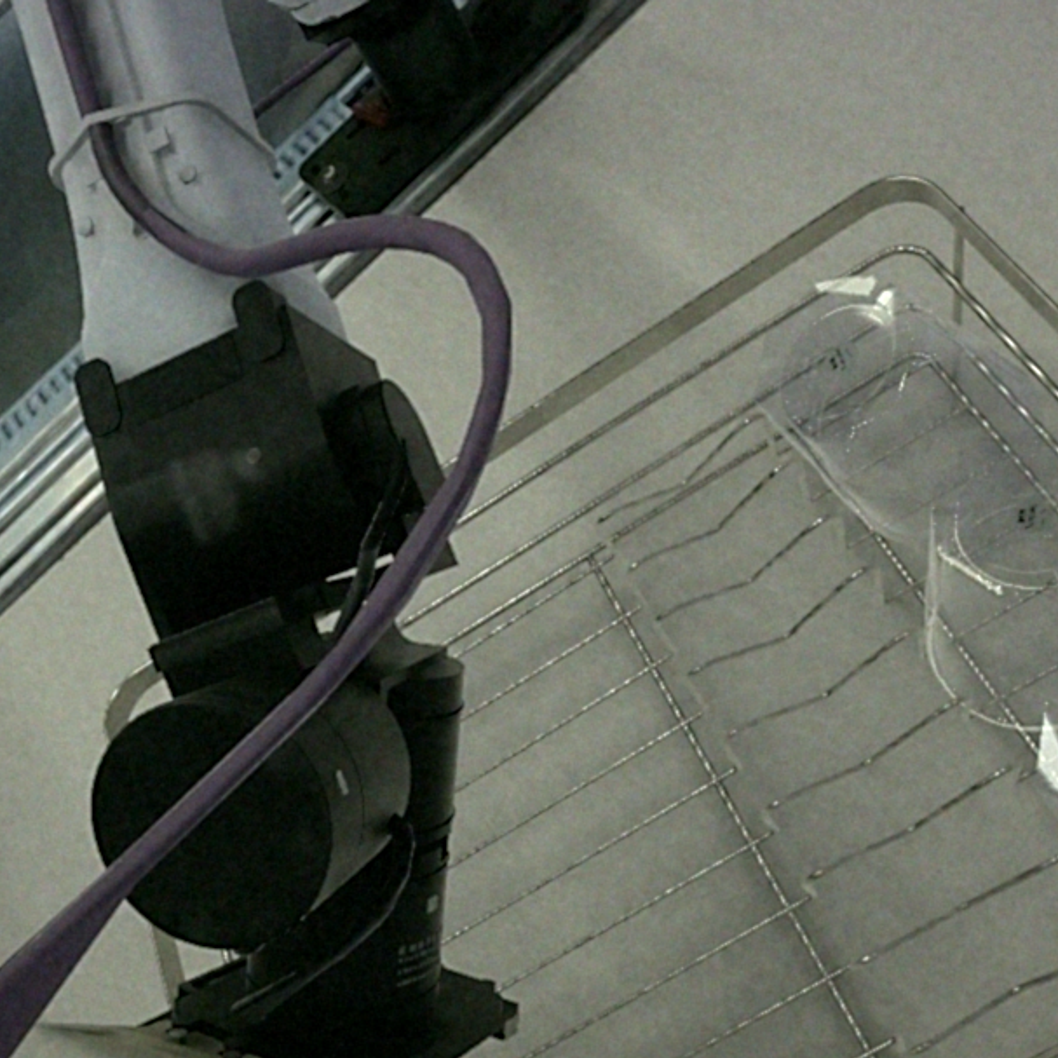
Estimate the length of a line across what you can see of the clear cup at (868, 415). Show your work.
Real size: about 7.3 cm
Edges: (816, 468), (958, 324)
Size in the image = sqrt((958 - 816)^2 + (468 - 324)^2) = 202 px
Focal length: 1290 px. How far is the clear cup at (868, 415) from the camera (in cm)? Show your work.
Distance from the camera = focal length * real size / size in the image = 1290 * 7.3 / 202 = 46.6 cm
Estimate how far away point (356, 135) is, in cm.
79.6
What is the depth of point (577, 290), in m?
0.690
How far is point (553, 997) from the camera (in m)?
0.539
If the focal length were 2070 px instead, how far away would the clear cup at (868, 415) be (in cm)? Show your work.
Distance from the camera = focal length * real size / size in the image = 2070 * 7.3 / 202 = 74.8 cm
